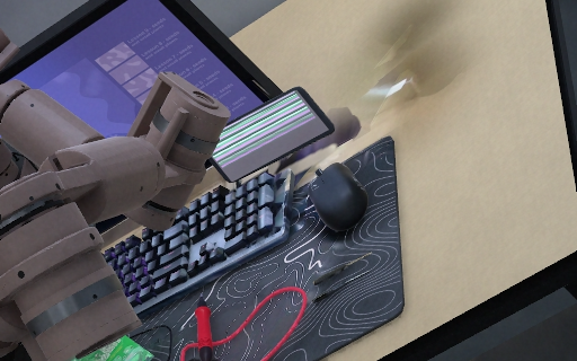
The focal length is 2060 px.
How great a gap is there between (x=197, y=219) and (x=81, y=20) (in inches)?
11.48

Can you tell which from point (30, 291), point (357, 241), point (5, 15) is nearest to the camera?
point (30, 291)

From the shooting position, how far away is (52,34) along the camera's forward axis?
247.3cm

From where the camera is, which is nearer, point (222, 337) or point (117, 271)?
point (222, 337)

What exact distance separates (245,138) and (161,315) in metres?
0.241

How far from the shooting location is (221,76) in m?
2.499

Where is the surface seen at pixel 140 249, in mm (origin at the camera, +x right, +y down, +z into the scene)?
(-187, 87, 2593)

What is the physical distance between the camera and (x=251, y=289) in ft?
7.986

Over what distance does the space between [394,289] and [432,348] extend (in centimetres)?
9.1

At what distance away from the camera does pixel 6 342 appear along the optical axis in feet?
5.871

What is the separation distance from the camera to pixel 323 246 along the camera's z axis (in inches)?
94.08

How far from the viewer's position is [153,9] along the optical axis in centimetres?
243.7

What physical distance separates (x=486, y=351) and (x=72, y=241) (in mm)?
1654

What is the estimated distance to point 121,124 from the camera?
100.52 inches

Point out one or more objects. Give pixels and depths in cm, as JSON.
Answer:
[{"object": "black mouse", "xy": [336, 208], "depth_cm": 236.9}, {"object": "phone", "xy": [272, 123], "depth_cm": 250.8}, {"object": "red probe", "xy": [203, 341], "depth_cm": 240.5}]

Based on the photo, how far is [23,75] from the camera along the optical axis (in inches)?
98.67

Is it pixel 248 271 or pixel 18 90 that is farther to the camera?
pixel 248 271

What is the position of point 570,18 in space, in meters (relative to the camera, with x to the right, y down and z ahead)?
(0.390, -0.223, 2.839)
